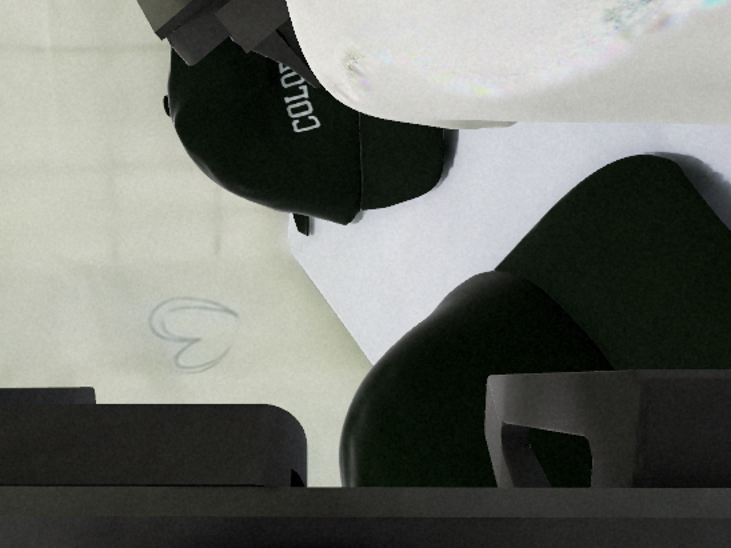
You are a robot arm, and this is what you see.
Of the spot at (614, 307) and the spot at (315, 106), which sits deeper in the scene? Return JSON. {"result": "spot at (315, 106)"}
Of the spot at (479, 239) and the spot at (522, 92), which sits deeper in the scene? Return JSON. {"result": "spot at (479, 239)"}
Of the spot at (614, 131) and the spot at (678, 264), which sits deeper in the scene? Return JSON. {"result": "spot at (614, 131)"}
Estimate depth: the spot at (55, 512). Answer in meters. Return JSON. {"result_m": 0.077}
